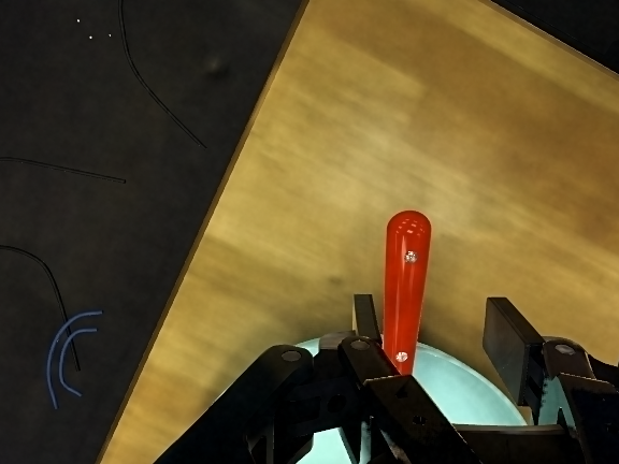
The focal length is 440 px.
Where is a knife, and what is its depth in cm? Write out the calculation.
Pixel: (407, 308)
Endpoints: (384, 289), (424, 293)
Size in the image = sqrt((424 - 384)**2 + (293 - 289)**2) = 40 px
Physical size ~ 1.6 cm
Depth = focal length * physical size / size in the image = 440 * 1.6 / 40 = 17.6 cm
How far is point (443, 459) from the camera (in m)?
0.07
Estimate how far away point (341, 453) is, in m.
0.24
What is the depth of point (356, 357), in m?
0.11
